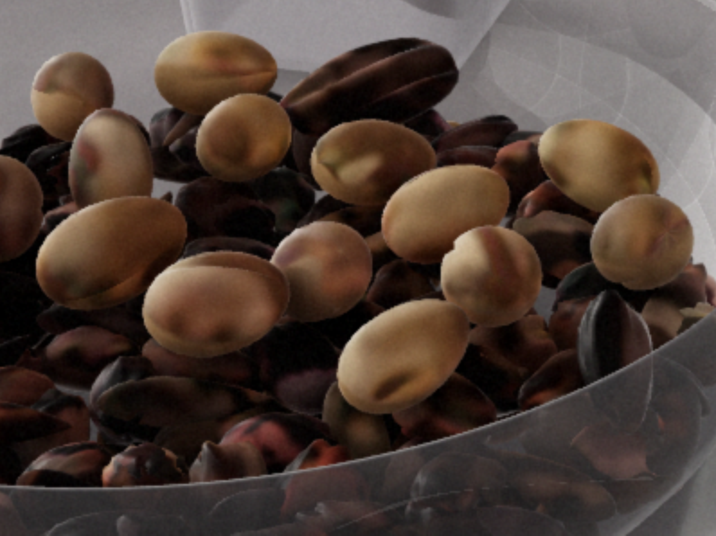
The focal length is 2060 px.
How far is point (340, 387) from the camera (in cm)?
24.8
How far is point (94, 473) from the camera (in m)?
0.244
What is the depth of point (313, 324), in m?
0.271
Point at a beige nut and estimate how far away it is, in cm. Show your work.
Location: (608, 157)
Opposite edges: (550, 179), (644, 144)
Size in pixels = sqrt((644 - 550)^2 + (179 - 144)^2) = 100 px
Real size: about 1.4 cm
Distance = focal length * real size / size in pixels = 2060 * 1.4 / 100 = 28.8 cm
